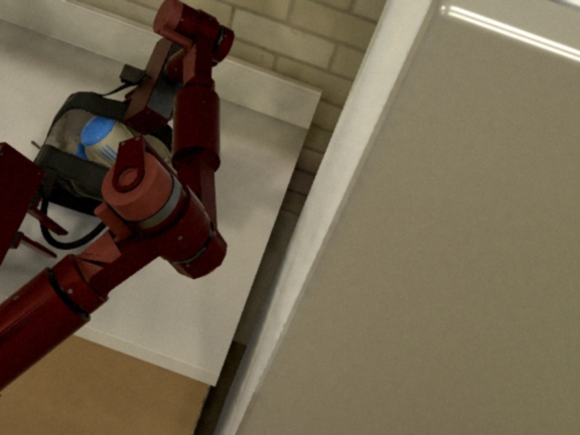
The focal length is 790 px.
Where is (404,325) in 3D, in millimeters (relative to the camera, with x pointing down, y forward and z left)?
(96, 707, -101)

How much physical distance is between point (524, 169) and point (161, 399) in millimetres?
1006

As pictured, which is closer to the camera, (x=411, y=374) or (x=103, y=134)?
(x=411, y=374)

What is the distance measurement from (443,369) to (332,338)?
10.5 cm

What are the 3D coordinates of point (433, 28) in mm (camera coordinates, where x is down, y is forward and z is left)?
(-118, 498, -89)

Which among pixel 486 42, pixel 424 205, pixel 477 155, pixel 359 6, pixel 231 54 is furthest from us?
pixel 231 54

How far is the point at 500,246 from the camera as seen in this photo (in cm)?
61.2

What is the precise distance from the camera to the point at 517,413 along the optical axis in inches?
29.83

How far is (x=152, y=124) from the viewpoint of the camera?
1.226 meters

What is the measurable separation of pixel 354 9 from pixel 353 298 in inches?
35.53

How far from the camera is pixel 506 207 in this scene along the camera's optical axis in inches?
22.98

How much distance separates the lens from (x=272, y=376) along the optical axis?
2.683 ft

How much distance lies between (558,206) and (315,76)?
1.076 metres

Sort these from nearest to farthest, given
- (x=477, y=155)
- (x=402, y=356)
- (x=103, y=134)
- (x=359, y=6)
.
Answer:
(x=477, y=155), (x=402, y=356), (x=103, y=134), (x=359, y=6)

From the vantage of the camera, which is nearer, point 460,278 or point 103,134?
point 460,278

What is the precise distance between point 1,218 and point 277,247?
954 millimetres

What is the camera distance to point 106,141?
1.317 meters

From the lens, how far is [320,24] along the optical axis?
1.515 metres

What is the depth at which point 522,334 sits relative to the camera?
67.7 centimetres

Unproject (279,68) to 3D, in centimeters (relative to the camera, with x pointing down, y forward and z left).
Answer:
(-30.2, 161.1, 2.2)

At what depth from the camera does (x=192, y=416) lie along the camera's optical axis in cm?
142.7

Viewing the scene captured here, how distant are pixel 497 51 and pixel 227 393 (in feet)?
6.152
